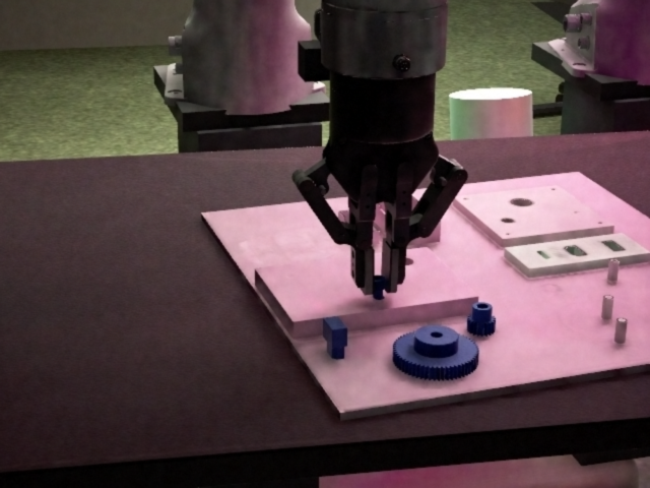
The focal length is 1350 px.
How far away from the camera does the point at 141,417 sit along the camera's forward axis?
0.896 metres

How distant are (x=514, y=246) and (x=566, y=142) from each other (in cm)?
34.4

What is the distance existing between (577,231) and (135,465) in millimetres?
491

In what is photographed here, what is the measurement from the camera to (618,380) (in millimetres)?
950

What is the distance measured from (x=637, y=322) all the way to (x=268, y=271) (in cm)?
28.7

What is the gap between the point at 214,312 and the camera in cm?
104.8

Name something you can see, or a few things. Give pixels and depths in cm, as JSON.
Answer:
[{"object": "blue disc", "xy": [427, 361], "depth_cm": 93.8}]

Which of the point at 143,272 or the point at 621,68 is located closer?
the point at 143,272

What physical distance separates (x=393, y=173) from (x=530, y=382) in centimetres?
17.9

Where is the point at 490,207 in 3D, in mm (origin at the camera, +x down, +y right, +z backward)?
(-33, 149, -1223)

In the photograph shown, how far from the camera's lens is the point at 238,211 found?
1231 mm

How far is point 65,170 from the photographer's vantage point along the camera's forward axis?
1.353m

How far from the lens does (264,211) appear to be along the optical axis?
1.231 metres

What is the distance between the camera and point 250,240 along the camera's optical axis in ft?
3.830

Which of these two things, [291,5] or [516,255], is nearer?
[516,255]

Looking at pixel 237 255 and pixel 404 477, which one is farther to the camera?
pixel 404 477

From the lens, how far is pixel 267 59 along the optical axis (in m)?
1.476

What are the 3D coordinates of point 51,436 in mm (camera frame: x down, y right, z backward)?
(124, -177, -872)
